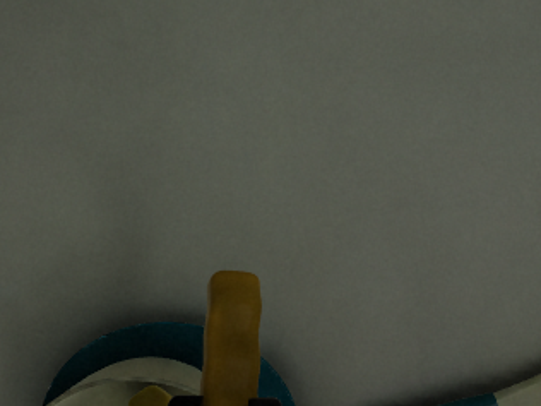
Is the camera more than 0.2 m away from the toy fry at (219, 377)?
No

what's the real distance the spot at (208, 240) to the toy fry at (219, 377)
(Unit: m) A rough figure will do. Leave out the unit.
0.09

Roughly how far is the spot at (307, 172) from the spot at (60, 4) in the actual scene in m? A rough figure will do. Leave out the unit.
0.10

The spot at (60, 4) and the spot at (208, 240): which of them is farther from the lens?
spot at (208, 240)

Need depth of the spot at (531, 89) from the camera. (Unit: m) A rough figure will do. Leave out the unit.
0.19

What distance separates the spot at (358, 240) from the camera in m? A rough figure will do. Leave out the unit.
0.20

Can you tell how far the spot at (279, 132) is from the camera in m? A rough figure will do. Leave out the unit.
0.19

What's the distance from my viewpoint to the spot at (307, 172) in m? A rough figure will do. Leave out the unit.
0.19

